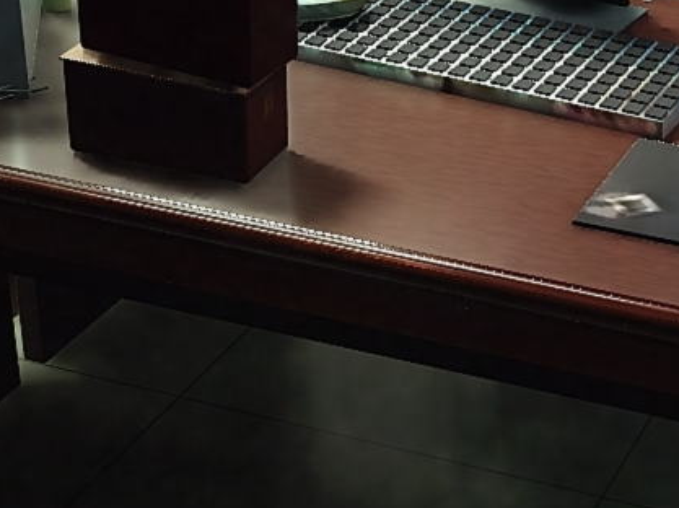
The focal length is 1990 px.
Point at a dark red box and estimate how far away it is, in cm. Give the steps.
Position in the image: (116, 90)
Endpoints: (66, 104), (287, 127)
Apparent size = √((287 − 66)² + (127 − 104)²) = 222 px
Actual size ≈ 16.7 cm
Depth = focal length × actual size / apparent size = 1990 × 16.7 / 222 = 149.7 cm
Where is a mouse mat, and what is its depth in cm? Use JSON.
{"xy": [673, 191], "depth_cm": 151.7}
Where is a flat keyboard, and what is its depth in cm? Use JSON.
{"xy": [492, 44], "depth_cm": 170.5}
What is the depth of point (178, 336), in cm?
280.8
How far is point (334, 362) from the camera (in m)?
2.77
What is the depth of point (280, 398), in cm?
268.1
